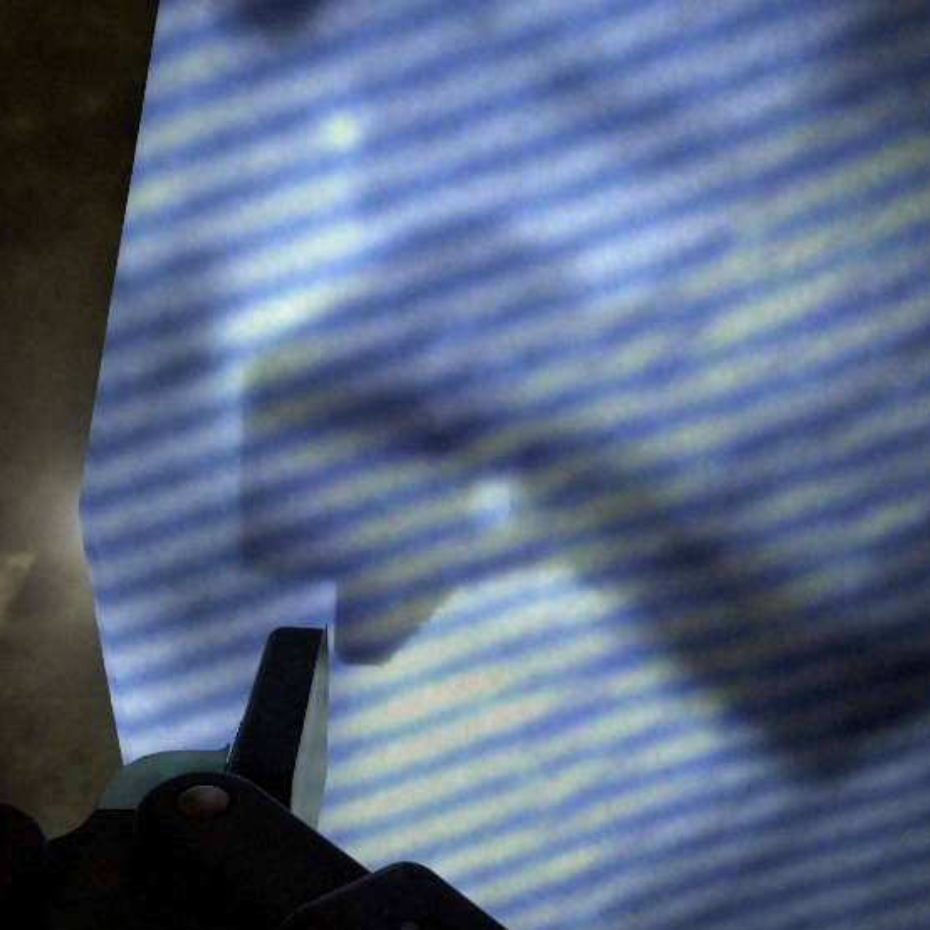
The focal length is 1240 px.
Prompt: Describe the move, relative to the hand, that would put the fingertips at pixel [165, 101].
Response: left: 6.3cm, then up: 7.4cm, then forward: 1.2cm

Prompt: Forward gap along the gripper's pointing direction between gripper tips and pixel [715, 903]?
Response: 0.6cm

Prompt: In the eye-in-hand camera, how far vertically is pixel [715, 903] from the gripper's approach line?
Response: down: 4.3cm

